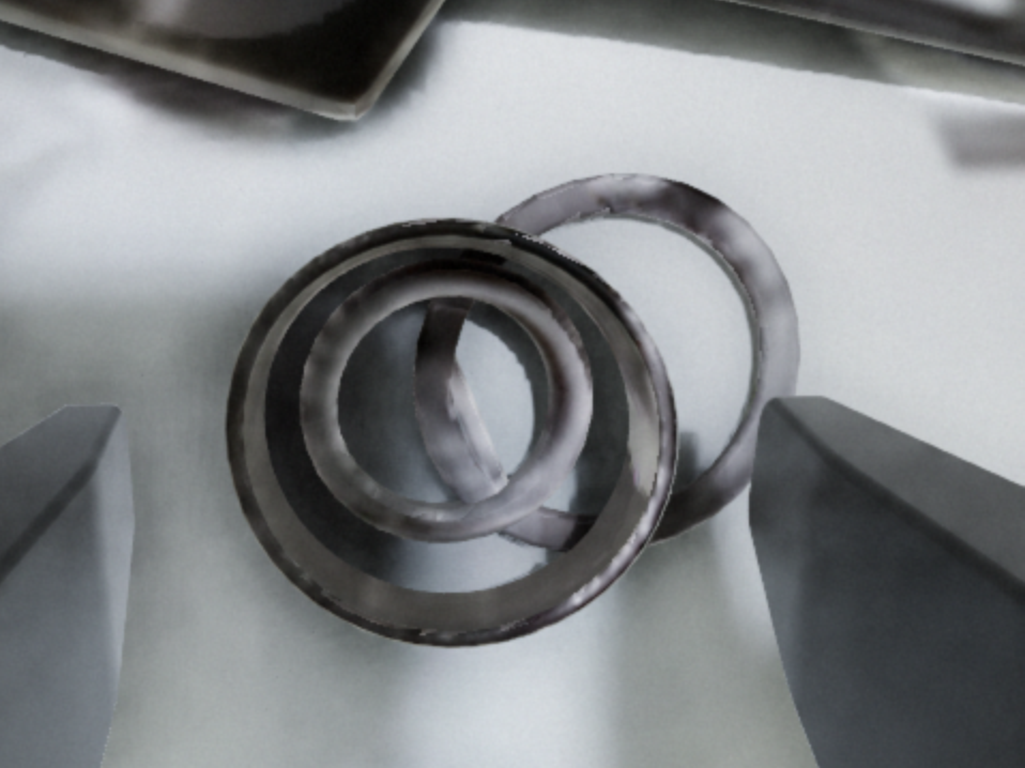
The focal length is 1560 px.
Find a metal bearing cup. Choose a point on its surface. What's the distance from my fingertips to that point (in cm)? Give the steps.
Where the fingertips would meet: at (441, 470), depth: about 11.4 cm
Metal bearing cup: at (486, 495), depth: about 13.0 cm
Ahead = object depth - fingertip depth = 13.0 - 11.4 = 1.6 cm
Right of the fingertips: about 0.5 cm
Down from the fingertips: about 0.2 cm
Distance = sqrt(ahead^2 + right^2 + down^2) = sqrt(1.6^2 + 0.5^2 + 0.2^2) = 1.7 cm
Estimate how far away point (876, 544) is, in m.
0.090
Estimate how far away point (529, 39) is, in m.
0.128
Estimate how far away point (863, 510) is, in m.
0.092
